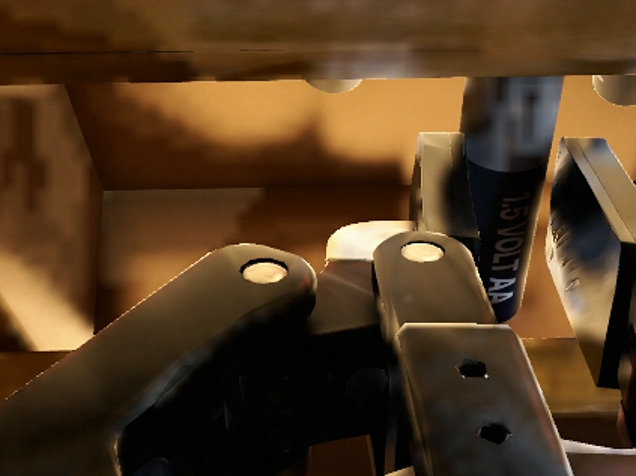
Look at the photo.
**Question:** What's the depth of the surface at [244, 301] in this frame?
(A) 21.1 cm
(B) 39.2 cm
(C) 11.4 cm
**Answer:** C

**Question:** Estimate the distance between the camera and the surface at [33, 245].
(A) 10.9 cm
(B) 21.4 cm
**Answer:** B

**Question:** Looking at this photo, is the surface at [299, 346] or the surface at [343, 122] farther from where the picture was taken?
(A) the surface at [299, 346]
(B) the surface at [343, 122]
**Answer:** B

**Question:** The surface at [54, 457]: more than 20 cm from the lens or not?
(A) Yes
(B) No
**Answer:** B

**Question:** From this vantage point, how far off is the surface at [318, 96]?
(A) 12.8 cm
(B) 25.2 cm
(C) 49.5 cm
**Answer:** B

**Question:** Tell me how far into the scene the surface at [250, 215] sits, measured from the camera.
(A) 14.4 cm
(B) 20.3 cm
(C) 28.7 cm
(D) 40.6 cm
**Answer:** C

